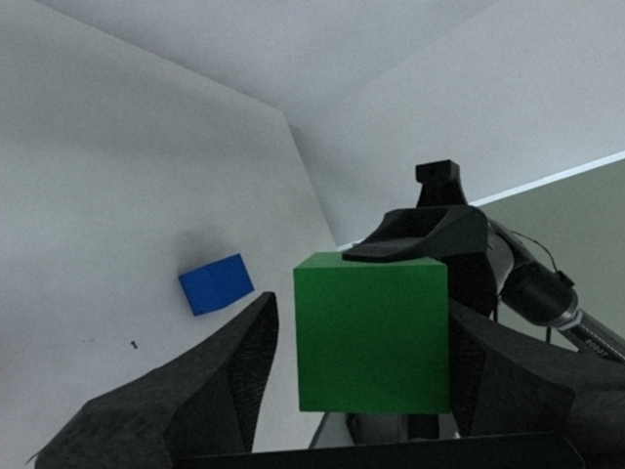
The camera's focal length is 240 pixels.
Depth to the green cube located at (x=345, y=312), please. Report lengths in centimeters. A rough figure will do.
8 centimetres
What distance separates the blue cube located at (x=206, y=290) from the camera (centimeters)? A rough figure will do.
27 centimetres
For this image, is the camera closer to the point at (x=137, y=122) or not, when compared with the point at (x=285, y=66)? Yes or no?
yes
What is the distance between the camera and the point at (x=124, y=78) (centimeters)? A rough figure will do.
32 centimetres
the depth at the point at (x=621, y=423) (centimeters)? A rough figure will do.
4 centimetres
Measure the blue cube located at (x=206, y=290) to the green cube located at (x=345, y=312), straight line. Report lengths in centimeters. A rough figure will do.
23 centimetres
